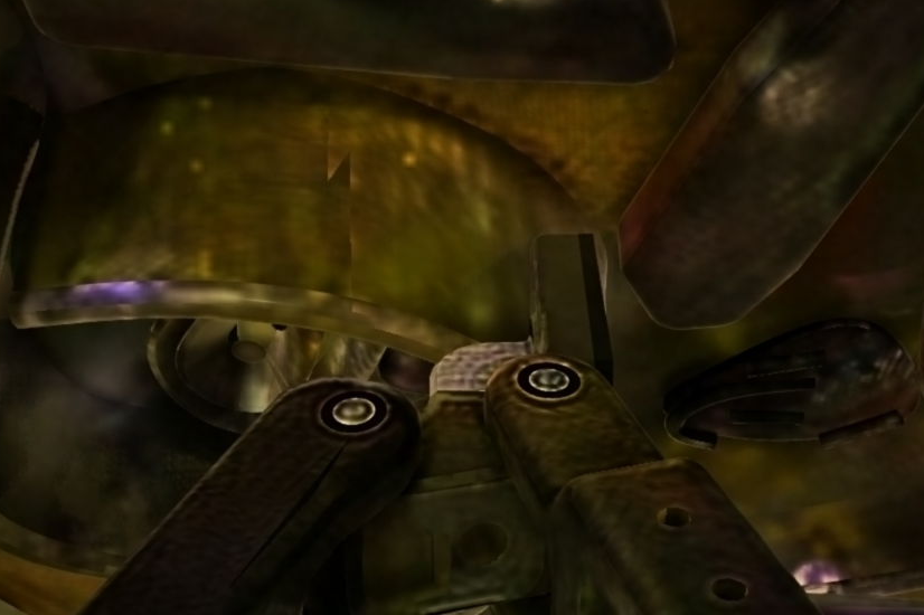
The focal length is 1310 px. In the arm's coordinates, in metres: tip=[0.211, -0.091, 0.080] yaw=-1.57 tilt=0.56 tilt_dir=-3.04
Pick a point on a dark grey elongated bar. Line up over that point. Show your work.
Dark grey elongated bar: at (763, 210)
Where the gripper would land: (724, 148)
Offset right in the image ≈ 0.008 m
Offset up in the image ≈ -0.016 m
Image right, in the arm's axes = (cos(yaw), sin(yaw)) = (cos(-1.57), sin(-1.57)) = (0.001, -1.000)
Image up, in the arm's axes = (-sin(yaw), cos(yaw)) = (1.000, 0.001)
Move = offset right · image right + offset up · image up = 0.008 · (0.001, -1.000) + (-0.016) · (1.000, 0.001) = (-0.016, -0.008) m
Goal = tip + move = (0.211, -0.091) + (-0.016, -0.008) = (0.195, -0.099) m
Length of the move = √((-0.016)² + (-0.008)²) = 0.018 m
Lined up already (within 0.02 m)? 0.018 < 0.02, so yes
